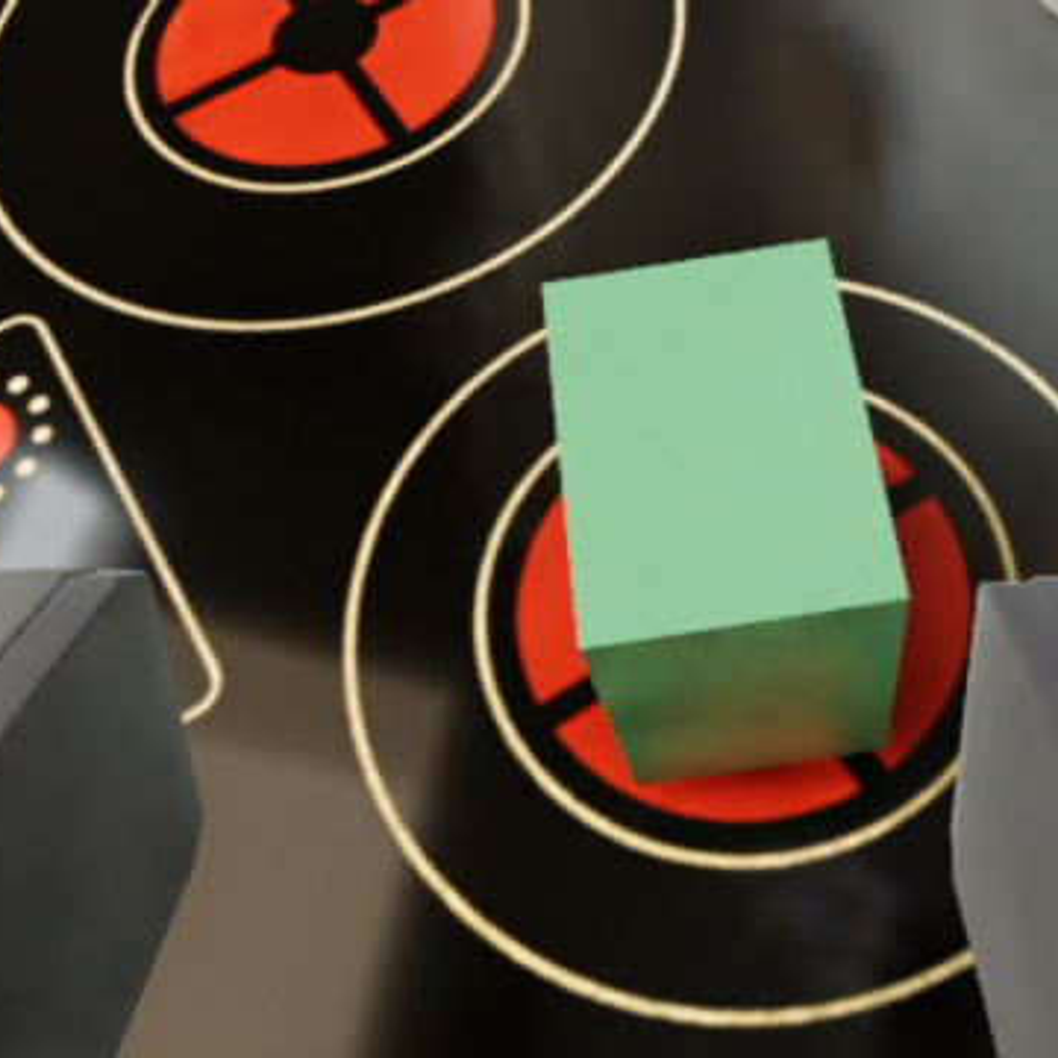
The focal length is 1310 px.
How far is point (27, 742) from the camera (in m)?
0.064
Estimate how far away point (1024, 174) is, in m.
0.172
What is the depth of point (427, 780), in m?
0.141
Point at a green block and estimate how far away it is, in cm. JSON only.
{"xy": [745, 598], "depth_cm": 10.5}
